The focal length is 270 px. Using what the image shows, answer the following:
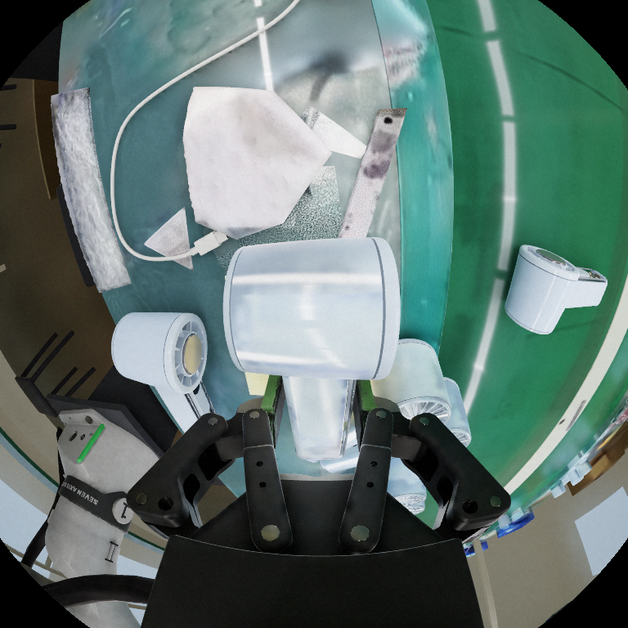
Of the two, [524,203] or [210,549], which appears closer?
[210,549]

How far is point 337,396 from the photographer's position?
0.126 meters

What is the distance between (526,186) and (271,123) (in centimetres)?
20.5

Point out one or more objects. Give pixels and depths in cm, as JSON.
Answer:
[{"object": "small speckled triangle", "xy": [172, 238], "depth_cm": 16.5}, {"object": "white charging cable", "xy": [181, 255], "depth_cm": 16.9}, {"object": "crumpled cloth", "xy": [244, 146], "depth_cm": 12.4}, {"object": "pale blue fan", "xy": [311, 306], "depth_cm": 8.3}, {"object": "long flat strip", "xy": [374, 151], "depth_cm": 13.6}]

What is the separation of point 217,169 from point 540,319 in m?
0.254

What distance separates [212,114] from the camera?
4.53 inches

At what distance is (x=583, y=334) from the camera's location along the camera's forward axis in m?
0.232

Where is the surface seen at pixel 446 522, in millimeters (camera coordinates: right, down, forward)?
(46, 73, 64)

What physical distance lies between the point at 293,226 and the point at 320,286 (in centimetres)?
9.4

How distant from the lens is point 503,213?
16.9 cm

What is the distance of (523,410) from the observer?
0.992 feet

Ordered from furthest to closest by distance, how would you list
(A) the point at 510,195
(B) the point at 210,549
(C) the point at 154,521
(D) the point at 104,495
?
(D) the point at 104,495 → (A) the point at 510,195 → (C) the point at 154,521 → (B) the point at 210,549

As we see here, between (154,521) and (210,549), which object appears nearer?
(210,549)

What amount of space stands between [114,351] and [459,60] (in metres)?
0.333

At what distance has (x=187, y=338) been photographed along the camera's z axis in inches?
6.76

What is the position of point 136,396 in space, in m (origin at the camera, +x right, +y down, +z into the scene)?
(-0.301, 0.140, 0.368)

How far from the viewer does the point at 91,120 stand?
0.365 ft

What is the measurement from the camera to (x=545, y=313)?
0.155m
